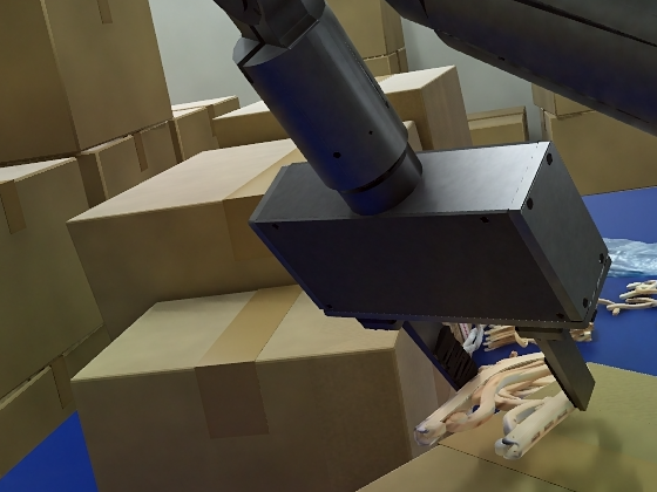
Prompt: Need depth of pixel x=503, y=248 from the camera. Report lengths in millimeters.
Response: 417 millimeters

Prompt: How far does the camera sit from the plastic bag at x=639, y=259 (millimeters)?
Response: 1432 millimeters

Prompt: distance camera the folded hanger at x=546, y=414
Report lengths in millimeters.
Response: 511 millimeters

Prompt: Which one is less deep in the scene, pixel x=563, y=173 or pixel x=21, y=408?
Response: pixel x=563, y=173

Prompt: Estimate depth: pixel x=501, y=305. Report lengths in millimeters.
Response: 454 millimeters

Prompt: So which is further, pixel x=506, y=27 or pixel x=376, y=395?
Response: pixel x=376, y=395

